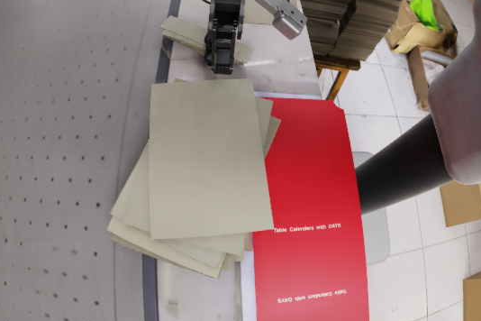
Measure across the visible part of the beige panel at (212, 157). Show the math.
Real size: about 15.8 cm
Endpoints: (148, 162), (262, 154)
Size in pixels = sqrt((262 - 148)^2 + (162 - 154)^2) = 114 px
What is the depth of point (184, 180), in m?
0.355
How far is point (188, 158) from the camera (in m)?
0.368
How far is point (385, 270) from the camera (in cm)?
117.1
